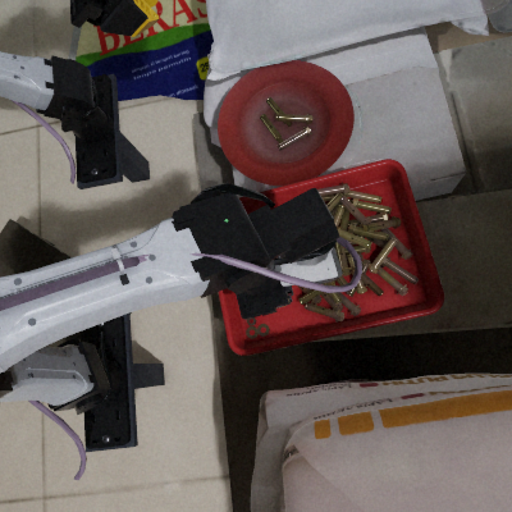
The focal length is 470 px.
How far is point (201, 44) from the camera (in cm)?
105.3
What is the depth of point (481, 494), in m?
0.369
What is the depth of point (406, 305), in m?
0.687
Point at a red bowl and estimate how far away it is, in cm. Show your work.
Pixel: (318, 95)
Edge pixels: (219, 136), (352, 110)
Apparent size = √((352 - 219)² + (136 - 110)²) = 136 px
True size ≈ 21.9 cm
Distance = focal length × true size / apparent size = 470 × 21.9 / 136 = 75.7 cm
